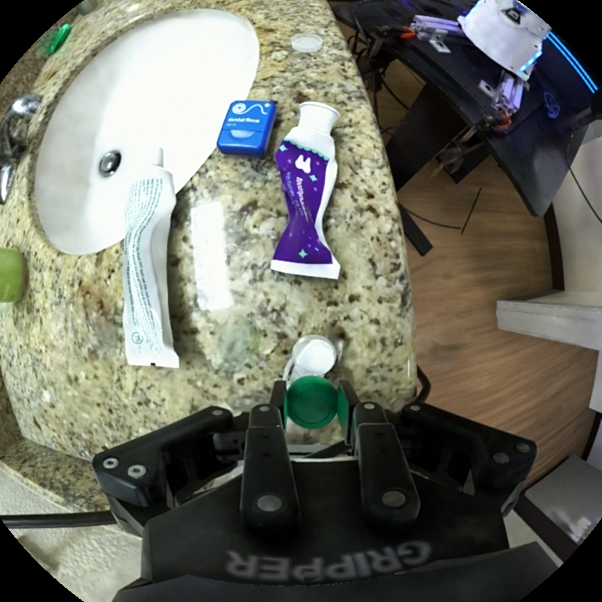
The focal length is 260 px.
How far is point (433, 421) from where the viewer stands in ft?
0.254

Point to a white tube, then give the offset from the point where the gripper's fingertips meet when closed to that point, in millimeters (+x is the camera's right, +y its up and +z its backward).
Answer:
[150,343], offset (-112, 25, -16)

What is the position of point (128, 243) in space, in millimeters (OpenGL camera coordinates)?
(-122, 41, -149)

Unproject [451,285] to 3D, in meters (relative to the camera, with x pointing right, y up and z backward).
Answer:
(0.682, 0.069, -1.024)

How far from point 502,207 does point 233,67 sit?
141.0 centimetres

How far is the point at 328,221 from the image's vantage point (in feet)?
0.597

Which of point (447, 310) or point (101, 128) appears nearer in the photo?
point (101, 128)

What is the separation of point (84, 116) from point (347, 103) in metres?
0.465

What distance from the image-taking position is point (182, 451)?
0.068 m

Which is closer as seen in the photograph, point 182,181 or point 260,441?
point 260,441

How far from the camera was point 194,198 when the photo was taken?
179 mm

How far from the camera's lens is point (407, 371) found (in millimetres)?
188

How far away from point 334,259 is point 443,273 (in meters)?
1.062

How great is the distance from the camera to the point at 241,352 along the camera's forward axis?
18.5 cm

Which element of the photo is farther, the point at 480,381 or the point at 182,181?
the point at 480,381

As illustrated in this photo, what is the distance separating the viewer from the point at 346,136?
179 millimetres

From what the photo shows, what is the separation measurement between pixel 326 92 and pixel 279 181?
0.345 ft

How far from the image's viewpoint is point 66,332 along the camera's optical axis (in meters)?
0.181
